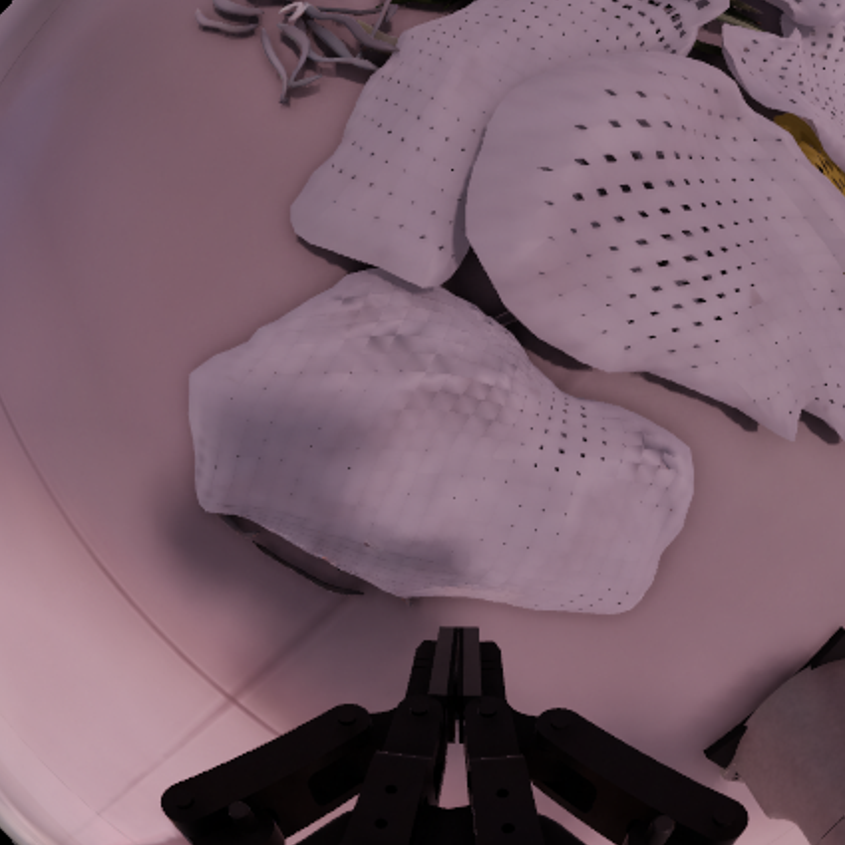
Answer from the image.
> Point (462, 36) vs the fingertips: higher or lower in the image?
higher
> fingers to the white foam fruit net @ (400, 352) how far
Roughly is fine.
around 0.14 m
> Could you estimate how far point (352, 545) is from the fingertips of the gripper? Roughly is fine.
around 0.11 m
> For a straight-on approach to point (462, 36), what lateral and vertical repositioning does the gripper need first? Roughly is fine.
left by 0.00 m, up by 0.29 m
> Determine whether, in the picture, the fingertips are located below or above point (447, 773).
above
